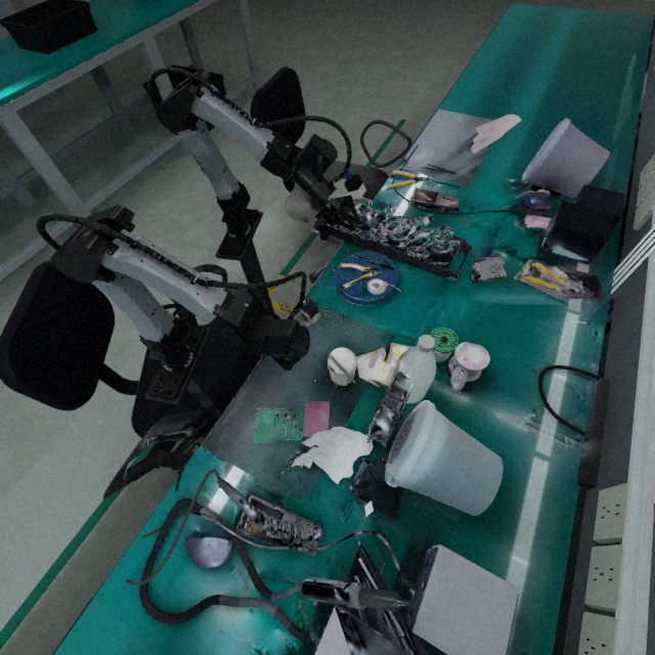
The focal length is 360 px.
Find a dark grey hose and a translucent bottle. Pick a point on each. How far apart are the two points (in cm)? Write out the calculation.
Dark grey hose: pixel (279, 613), depth ≈ 59.7 cm
Translucent bottle: pixel (425, 372), depth ≈ 69.5 cm
Difference across the image ≈ 46.7 cm
Depth difference = 69.5 − 59.7 = 9.8 cm
Total distance = √(difference across the image² + depth difference²) = √(46.7² + 9.8²) = 47.7 cm
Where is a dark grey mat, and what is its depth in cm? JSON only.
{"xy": [236, 430], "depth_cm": 80.0}
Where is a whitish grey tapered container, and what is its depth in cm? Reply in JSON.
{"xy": [424, 453], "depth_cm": 60.1}
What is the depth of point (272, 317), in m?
0.650
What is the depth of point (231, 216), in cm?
102.9
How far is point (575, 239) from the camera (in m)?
0.965
